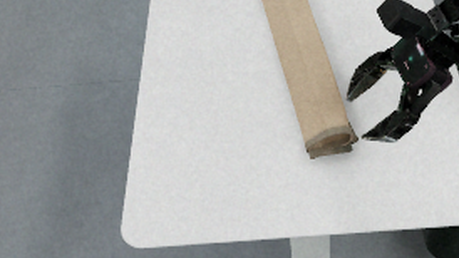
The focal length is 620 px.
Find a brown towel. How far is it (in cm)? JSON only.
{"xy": [314, 74], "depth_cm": 113.8}
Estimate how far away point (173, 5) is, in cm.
135.1
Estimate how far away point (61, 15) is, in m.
2.60
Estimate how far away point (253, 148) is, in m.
1.07
